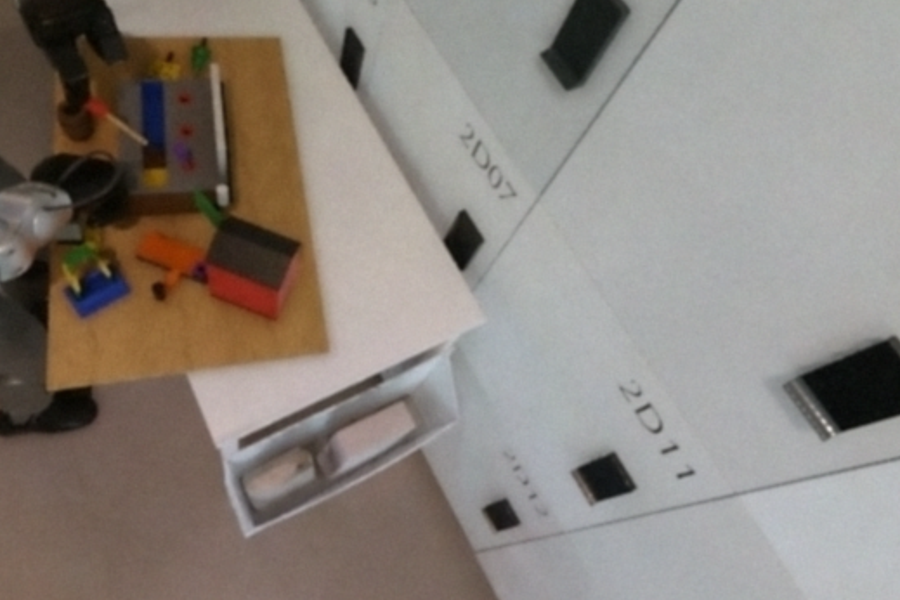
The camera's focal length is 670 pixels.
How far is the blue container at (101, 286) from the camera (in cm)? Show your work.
Actual size: about 6.8 cm
Opposite edges: (71, 304), (121, 276)
Apparent size = sqrt((121 - 71)^2 + (304 - 276)^2) = 57 px
Depth = focal length * actual size / apparent size = 670 * 6.8 / 57 = 79.9 cm
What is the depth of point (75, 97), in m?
0.75
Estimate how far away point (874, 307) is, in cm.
49.1
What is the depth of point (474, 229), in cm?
96.9
